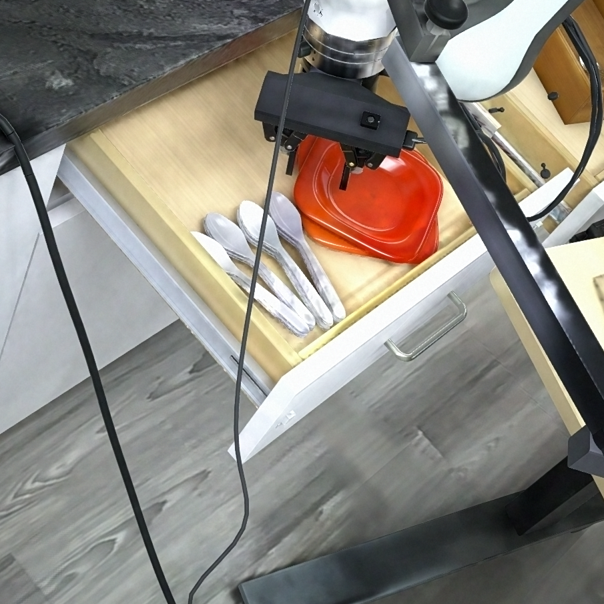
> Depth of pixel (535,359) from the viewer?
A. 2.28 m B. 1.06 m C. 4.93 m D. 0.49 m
B
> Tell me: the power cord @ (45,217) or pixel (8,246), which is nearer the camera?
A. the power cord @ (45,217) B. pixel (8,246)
A
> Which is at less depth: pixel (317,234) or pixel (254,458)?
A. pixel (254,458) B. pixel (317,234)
B
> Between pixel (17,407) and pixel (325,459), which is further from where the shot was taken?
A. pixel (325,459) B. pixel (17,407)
A
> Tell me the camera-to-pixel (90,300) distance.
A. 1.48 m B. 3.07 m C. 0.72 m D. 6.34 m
A
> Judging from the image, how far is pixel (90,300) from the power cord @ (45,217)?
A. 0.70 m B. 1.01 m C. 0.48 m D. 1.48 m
C
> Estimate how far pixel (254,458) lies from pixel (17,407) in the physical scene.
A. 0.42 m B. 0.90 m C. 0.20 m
A
